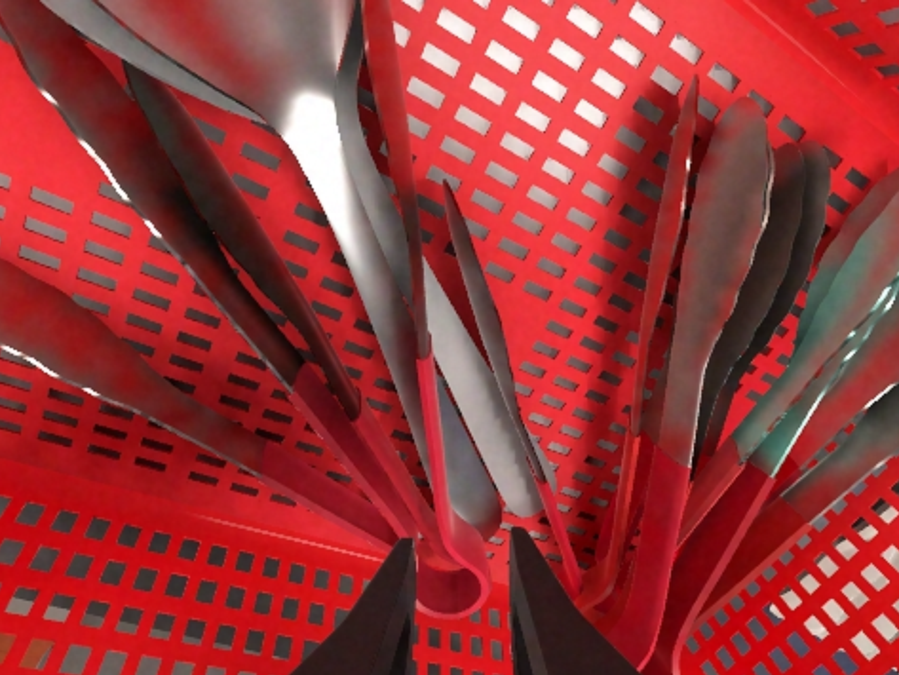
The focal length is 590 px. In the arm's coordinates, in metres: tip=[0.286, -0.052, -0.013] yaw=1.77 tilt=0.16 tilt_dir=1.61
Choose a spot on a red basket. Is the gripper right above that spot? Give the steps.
Red basket: at (803, 65)
Going straight down, the gripper lands at: (431, 389)
Error right in the image ~ 0.126 m
Error up in the image ~ 0.088 m
Image right, in the arm's axes = (cos(yaw), sin(yaw)) = (cos(1.77), sin(1.77)) = (-0.198, 0.980)
Image up, in the arm's axes = (-sin(yaw), cos(yaw)) = (-0.980, -0.198)
Move = error right * image right + error up * image up = 0.126 * (-0.198, 0.980) + 0.088 * (-0.980, -0.198) = (-0.111, 0.106) m
Goal = tip + move = (0.286, -0.052) + (-0.111, 0.106) = (0.175, 0.054) m
Length of the move = sqrt((-0.111)**2 + 0.106**2) = 0.153 m
Lined up (within 0.02 m)? 0.153 >= 0.02, so no
